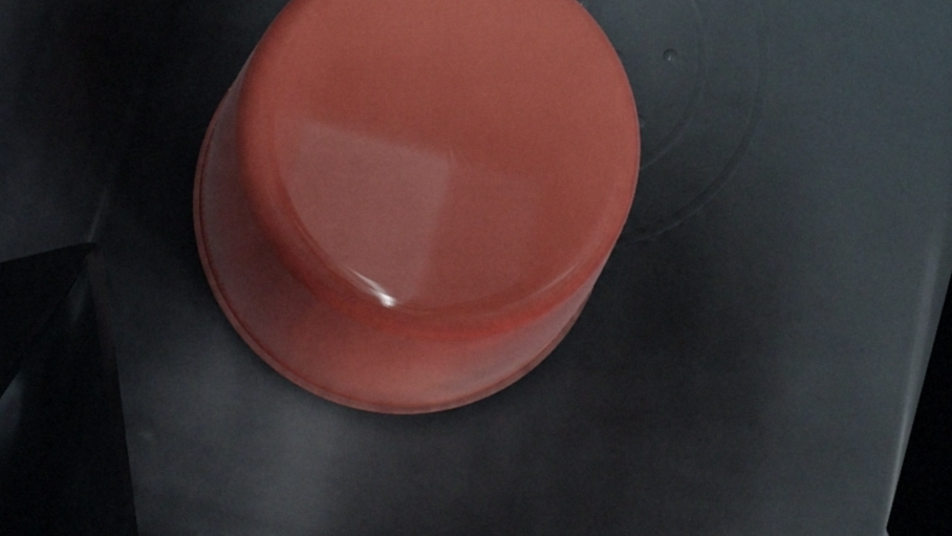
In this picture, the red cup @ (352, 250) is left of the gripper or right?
left

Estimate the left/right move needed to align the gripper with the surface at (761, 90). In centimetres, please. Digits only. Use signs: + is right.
4.3

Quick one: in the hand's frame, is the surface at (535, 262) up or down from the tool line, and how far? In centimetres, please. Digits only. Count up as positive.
-1.1

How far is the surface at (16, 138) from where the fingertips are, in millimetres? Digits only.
98

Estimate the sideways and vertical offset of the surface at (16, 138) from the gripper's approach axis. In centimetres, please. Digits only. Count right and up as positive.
(-6.0, -1.0)

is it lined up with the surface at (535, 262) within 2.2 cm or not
Yep

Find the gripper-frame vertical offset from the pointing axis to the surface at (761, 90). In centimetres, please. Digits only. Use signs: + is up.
-1.1

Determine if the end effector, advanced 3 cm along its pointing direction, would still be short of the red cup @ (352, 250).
Yep

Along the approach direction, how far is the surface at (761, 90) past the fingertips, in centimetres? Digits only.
10.0

